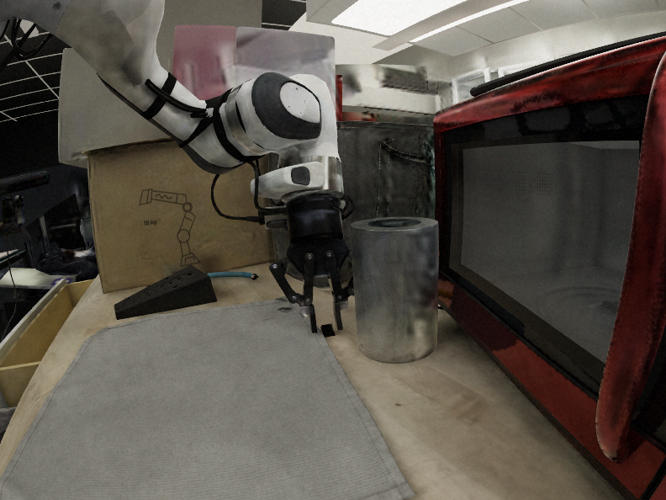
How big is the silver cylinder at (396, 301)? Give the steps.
Real size ≈ 17.4 cm
Opposite edges: (393, 217), (399, 363)
Size in pixels = √((399 − 393)² + (363 − 217)²) = 146 px
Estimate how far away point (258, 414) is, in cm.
27.7
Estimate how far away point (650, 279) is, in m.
0.099
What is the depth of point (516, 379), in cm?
25.5
